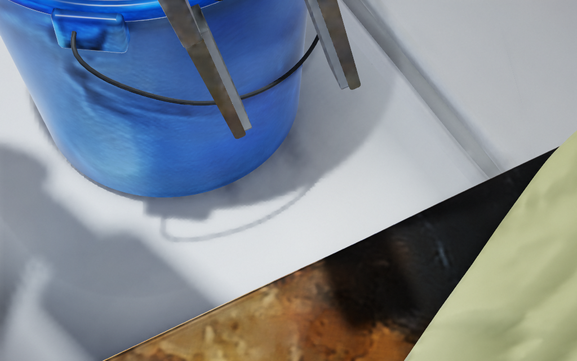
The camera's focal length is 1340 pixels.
distance camera the spot at pixel <561, 102>
about 106.4 centimetres
distance camera the spot at pixel <199, 222>
about 101.5 centimetres
distance camera the spot at pixel <259, 130>
about 99.1 centimetres
distance camera the spot at pixel <404, 189>
about 102.8 centimetres
distance camera the spot at pixel <231, 199>
about 102.7 centimetres
